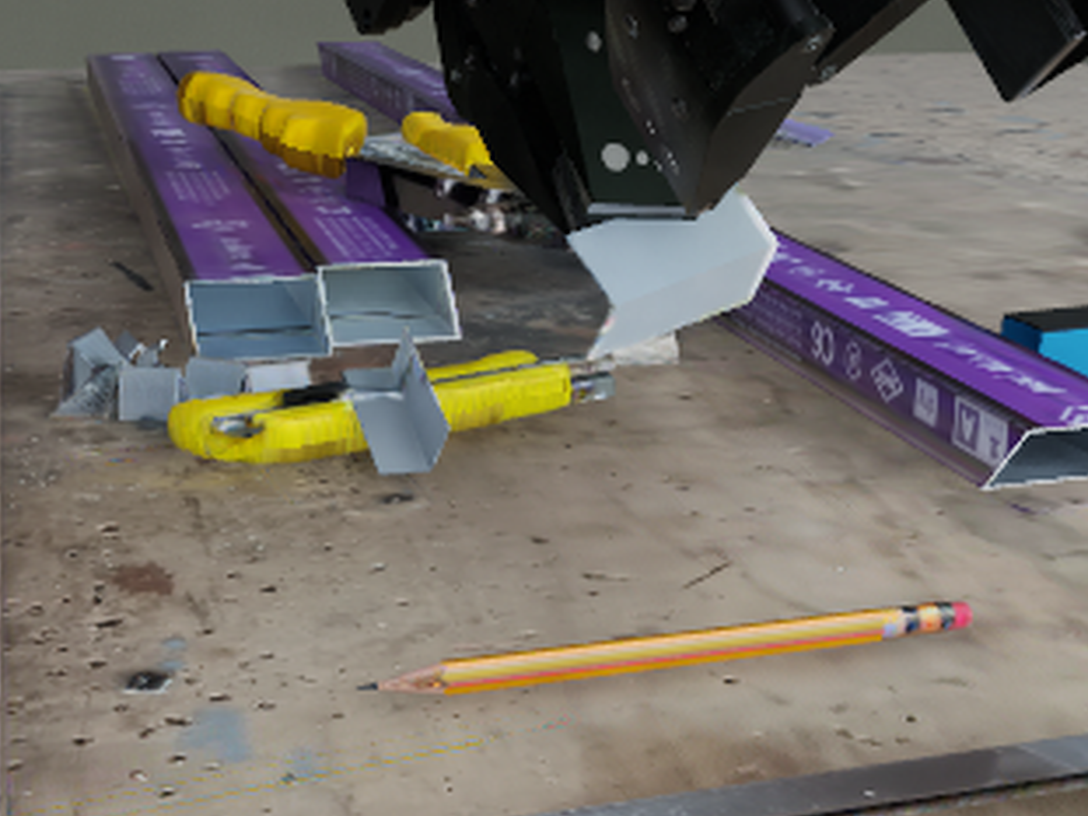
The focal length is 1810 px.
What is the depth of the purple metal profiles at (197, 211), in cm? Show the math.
Real span ≈ 5.9 cm
Endpoints: (144, 232), (254, 189)
Span in pixels = sqrt((254 - 144)^2 + (232 - 189)^2) = 118 px
Distance from the camera = focal length * real span / span in pixels = 1810 * 5.9 / 118 = 90.5 cm
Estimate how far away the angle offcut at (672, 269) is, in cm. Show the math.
Real span ≈ 2.3 cm
Endpoints: (657, 221), (690, 321)
Span in pixels = sqrt((690 - 657)^2 + (321 - 221)^2) = 105 px
Distance from the camera = focal length * real span / span in pixels = 1810 * 2.3 / 105 = 39.6 cm
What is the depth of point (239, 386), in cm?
63.2
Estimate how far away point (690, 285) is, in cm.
37.3
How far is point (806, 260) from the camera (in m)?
0.76
